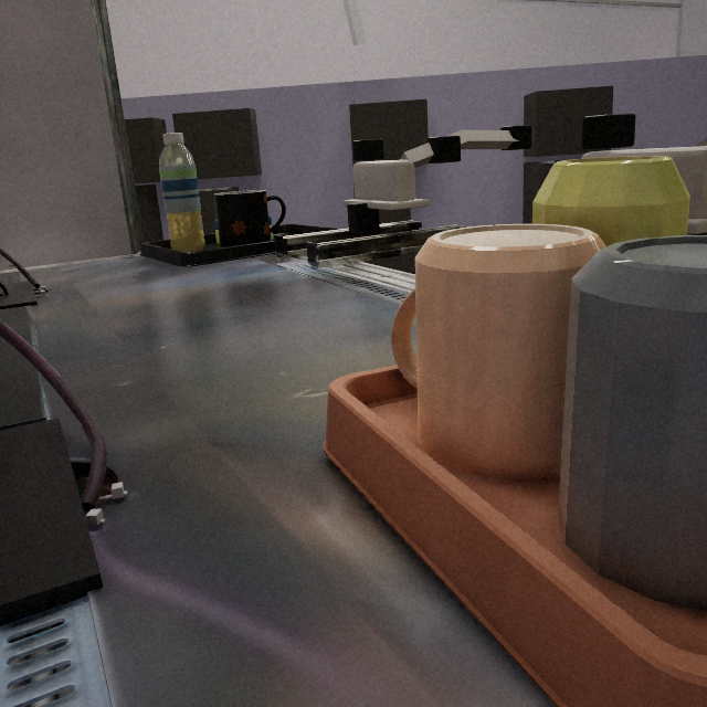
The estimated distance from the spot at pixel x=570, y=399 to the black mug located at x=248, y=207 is 90.3 cm.
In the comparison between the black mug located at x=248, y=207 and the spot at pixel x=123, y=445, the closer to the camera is the spot at pixel x=123, y=445.
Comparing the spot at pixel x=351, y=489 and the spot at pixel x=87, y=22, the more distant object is the spot at pixel x=87, y=22.
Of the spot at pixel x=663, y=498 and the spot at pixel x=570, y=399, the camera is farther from the spot at pixel x=570, y=399.
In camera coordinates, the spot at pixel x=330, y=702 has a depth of 18.2 cm.
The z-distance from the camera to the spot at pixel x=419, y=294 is 26.2 cm.
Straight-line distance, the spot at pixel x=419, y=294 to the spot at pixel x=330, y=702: 14.8 cm.
